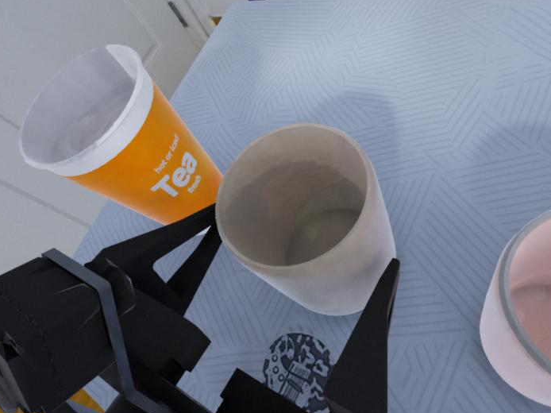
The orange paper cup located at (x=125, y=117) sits 192 millimetres from the camera.
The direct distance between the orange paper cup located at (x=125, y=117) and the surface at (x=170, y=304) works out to 104 millimetres.
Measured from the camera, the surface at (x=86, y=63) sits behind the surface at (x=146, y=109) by 31 millimetres.
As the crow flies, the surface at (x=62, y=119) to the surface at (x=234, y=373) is 193 millimetres.
